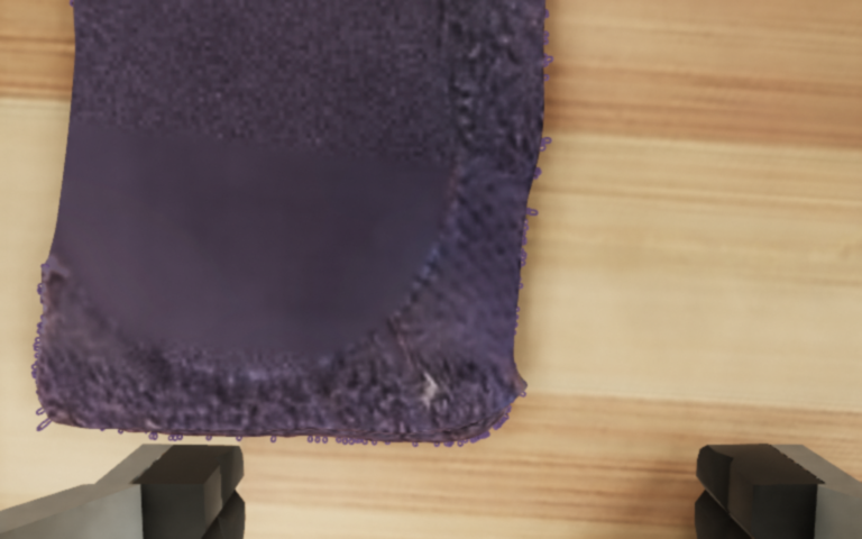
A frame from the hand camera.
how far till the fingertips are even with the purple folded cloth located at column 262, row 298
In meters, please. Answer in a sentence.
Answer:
Measured along the approach axis, the fingertips are short of the purple folded cloth located at column 262, row 298 by 0.033 m.
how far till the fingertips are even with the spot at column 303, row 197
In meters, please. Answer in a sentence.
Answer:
Measured along the approach axis, the fingertips are short of the spot at column 303, row 197 by 0.032 m.
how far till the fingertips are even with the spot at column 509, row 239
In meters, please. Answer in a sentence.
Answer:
Measured along the approach axis, the fingertips are short of the spot at column 509, row 239 by 0.033 m.
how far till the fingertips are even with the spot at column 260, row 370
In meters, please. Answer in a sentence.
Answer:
Measured along the approach axis, the fingertips are short of the spot at column 260, row 370 by 0.034 m.
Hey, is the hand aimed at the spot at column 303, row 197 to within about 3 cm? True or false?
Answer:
False
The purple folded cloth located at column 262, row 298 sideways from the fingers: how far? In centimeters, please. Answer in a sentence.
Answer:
Compared with the fingertips, the purple folded cloth located at column 262, row 298 sits off to the side by 4.2 cm left.
